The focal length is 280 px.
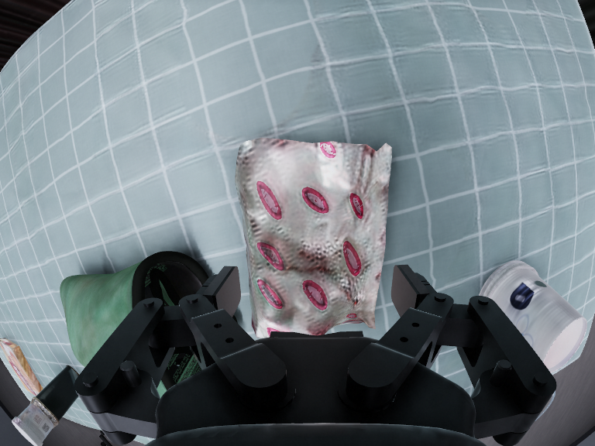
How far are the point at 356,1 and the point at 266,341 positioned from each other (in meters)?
0.228

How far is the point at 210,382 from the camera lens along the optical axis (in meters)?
0.062

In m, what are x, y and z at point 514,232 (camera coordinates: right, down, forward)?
(0.197, 0.009, 0.196)

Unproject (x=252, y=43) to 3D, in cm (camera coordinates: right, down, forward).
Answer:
(-3.4, -13.4, 17.3)

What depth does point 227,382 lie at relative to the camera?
0.207 feet

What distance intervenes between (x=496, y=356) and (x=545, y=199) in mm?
216

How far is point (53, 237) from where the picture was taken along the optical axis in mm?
224

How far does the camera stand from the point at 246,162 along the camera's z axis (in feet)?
0.547

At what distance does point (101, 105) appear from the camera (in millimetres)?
187

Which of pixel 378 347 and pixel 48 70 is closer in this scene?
pixel 378 347

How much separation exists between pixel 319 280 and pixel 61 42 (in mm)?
353

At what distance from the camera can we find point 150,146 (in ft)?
0.640

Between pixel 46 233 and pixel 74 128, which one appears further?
pixel 46 233

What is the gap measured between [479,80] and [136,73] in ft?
0.927

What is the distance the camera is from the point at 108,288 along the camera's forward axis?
17.0 centimetres

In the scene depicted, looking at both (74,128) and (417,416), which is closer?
(417,416)

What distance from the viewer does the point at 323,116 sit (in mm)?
184
